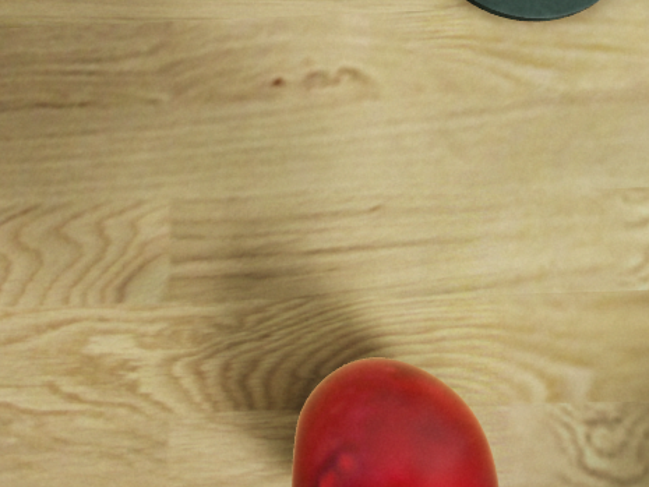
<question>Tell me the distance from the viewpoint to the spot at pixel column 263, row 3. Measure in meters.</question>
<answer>about 0.235 m</answer>
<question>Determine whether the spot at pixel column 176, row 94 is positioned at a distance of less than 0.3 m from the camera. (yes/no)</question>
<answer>yes</answer>
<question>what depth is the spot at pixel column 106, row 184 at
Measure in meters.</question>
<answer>about 0.215 m</answer>
